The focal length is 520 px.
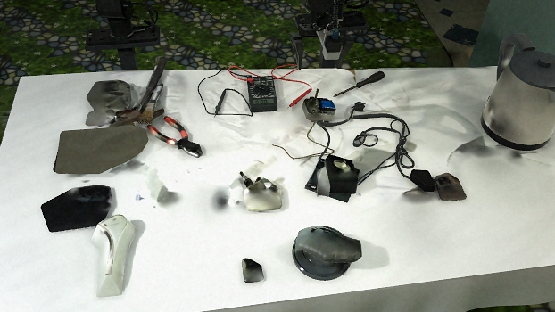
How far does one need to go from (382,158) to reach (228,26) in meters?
1.530

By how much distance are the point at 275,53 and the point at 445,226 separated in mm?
1471

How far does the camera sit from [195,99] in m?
1.366

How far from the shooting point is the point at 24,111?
1.324 meters

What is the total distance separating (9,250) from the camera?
3.430 ft

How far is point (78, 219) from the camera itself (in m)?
1.088

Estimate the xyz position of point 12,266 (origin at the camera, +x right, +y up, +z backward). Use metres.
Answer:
(-0.515, -0.216, -1.019)

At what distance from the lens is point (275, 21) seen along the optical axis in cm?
255.2

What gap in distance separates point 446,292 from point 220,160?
564mm

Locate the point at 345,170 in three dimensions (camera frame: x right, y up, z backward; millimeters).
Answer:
(149, -32, -1142)

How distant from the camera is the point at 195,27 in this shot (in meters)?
2.529

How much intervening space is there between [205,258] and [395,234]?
15.40 inches

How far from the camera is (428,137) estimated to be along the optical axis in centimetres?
128.0

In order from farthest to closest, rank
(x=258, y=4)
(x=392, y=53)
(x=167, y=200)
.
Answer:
1. (x=258, y=4)
2. (x=392, y=53)
3. (x=167, y=200)

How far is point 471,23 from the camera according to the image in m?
2.444

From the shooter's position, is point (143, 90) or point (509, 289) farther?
point (143, 90)

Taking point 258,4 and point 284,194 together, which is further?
point 258,4

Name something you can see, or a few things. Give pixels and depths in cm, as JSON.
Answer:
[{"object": "dark gray faceted slab", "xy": [115, 101], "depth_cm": 132.3}, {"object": "blue coil motor", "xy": [310, 105], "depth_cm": 128.1}, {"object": "flat olive-brown slab", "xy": [125, 144], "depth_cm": 122.1}, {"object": "silver kettle", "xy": [512, 115], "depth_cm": 120.3}, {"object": "flat black slab", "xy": [70, 210], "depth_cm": 110.2}]
